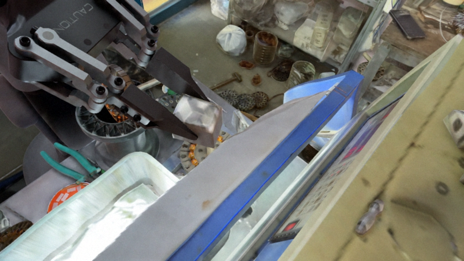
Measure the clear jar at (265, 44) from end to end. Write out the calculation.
Real size ~ 20.2 cm
Endpoints: (261, 63), (268, 32)
Size in the image = sqrt((268 - 261)**2 + (63 - 32)**2) = 32 px
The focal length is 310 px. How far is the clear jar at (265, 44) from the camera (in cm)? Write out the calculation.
Depth = focal length * real size / size in the image = 310 * 20.2 / 32 = 195.7 cm
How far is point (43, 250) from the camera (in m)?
0.40
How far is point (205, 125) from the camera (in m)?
0.22
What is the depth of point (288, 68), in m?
1.98
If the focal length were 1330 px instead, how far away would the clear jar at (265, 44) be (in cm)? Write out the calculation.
Depth = focal length * real size / size in the image = 1330 * 20.2 / 32 = 839.6 cm
